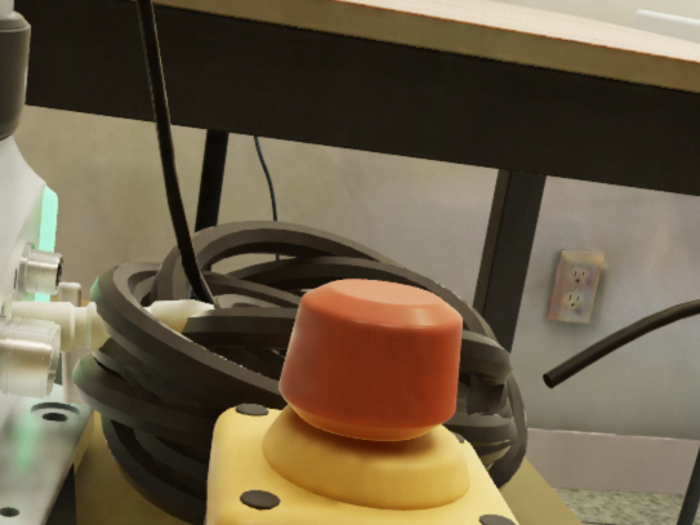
The emergency stop button near (404, 345) closer than 20 in to the lens?
a) Yes
b) No
a)
How far back from the lens is pixel (383, 350)?
a) 6.4 in
b) 10.9 in
b)
What's the depth of pixel (201, 36) in this frame?
a) 26.9 in
b) 16.1 in
c) 9.7 in
a)
From the emergency stop button near (404, 345), how far is pixel (160, 188)?
a) 56.9 in
b) 275.1 in
c) 25.9 in
d) 125.1 in
a)
Range to pixel (490, 272)?
a) 26.0 in
b) 12.1 in
c) 55.9 in
c)
Depth reading at pixel (160, 188)?
a) 24.8 in
b) 40.7 in
c) 66.6 in
c)
Would you say pixel (272, 128) is behind pixel (531, 444), depth-wise, from the camera's view?
a) Yes
b) No
b)
